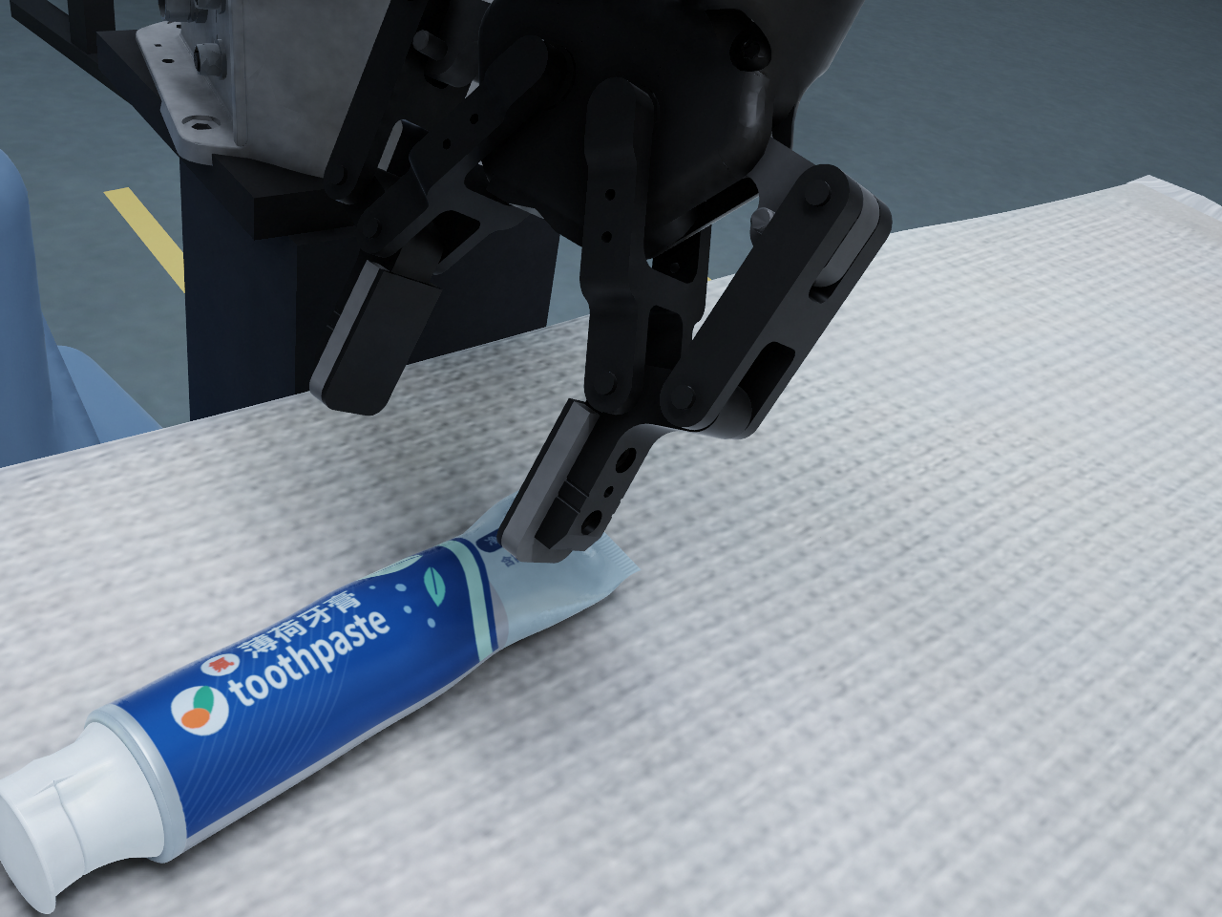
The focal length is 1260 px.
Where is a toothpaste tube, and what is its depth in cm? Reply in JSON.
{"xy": [284, 695], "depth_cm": 28.9}
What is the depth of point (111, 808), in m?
0.264
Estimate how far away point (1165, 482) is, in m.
0.487
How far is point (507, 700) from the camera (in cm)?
34.2
